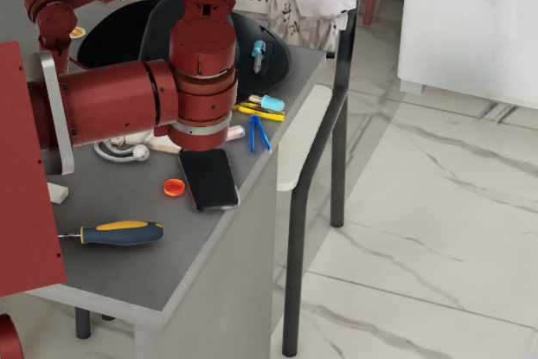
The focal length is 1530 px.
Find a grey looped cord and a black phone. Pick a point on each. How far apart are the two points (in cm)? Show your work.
Grey looped cord: at (140, 151), depth ≈ 258.2 cm
Black phone: at (204, 182), depth ≈ 253.3 cm
Difference across the image ≈ 12.0 cm
Depth difference = 258.2 − 253.3 = 4.9 cm
Straight-line distance = √(difference across the image² + depth difference²) = √(12.0² + 4.9²) = 13.0 cm
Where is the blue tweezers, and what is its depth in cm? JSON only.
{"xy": [256, 119], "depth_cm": 268.6}
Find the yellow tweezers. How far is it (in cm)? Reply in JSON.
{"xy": [238, 107], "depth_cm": 272.4}
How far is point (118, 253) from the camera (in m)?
2.39
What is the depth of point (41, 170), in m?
1.85
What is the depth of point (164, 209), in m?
2.49
